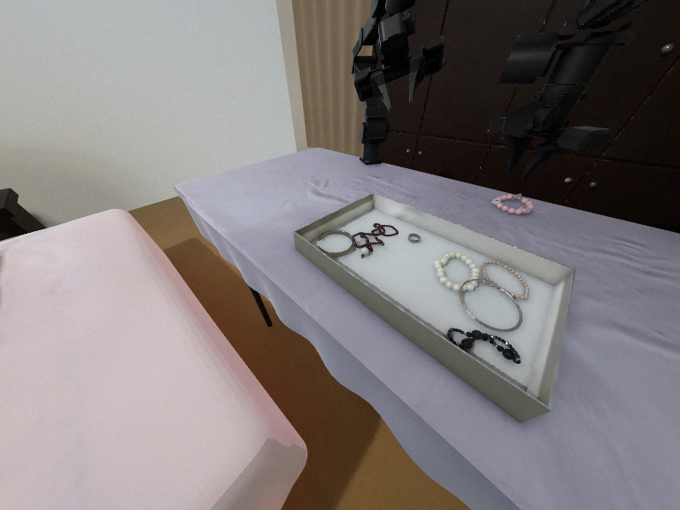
If I'm looking through this camera, how far away is the black bead bracelet at (x=508, y=355)? In millimetres, please.
205 mm

What distance is there between the small bead bracelet at (x=524, y=296) and the white bead bracelet at (x=447, y=256)? In millimetres, please.
105 mm

Camera distance of the small bead bracelet at (x=524, y=296)? In millimetres, please.
264 mm

Roughly how far is the black bead bracelet at (x=508, y=355) from the grey open tray at (x=417, y=310) in the actual scene? In millimetres, please.
96 mm

What is the distance between the pink bead charm bracelet at (x=522, y=209) and the dark red bead necklace at (x=370, y=248), measured point to point? In millimetres, please.
368 mm

